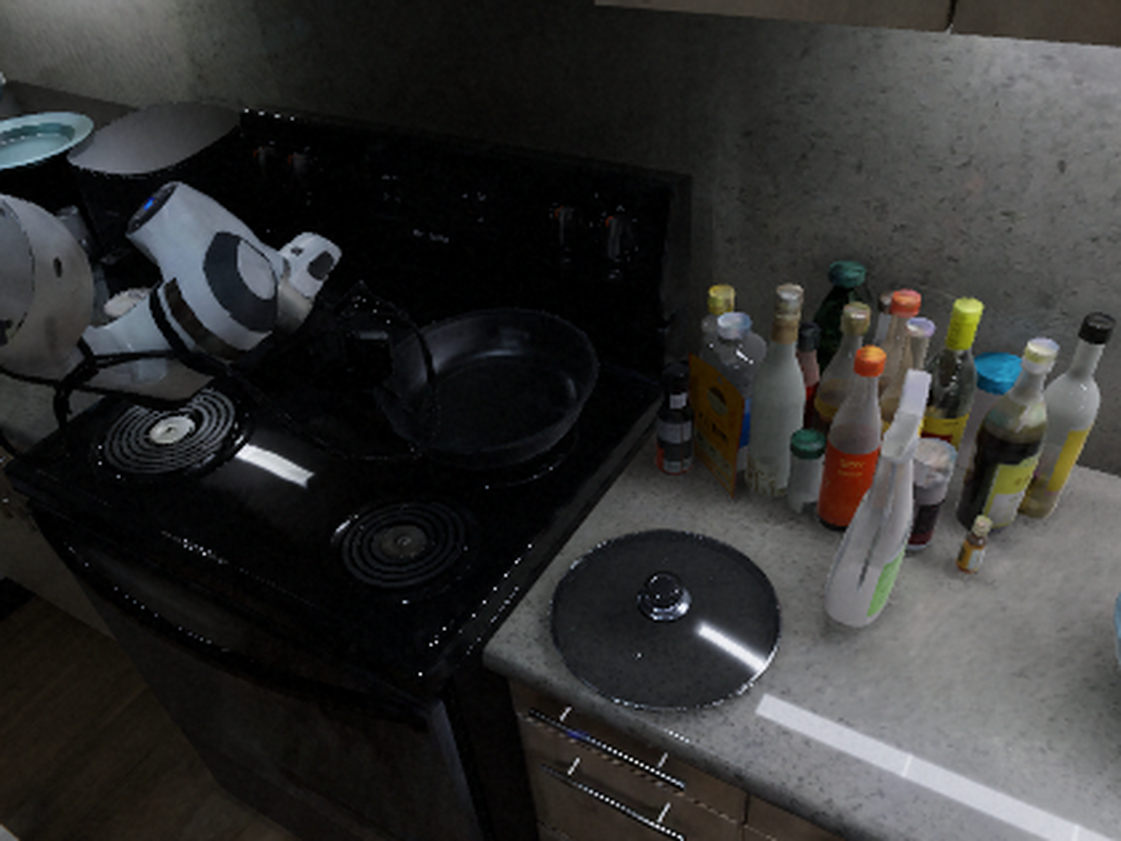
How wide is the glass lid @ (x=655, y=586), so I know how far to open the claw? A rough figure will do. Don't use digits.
Twenty-six centimetres

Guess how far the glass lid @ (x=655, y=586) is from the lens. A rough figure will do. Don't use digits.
Ninety-nine centimetres

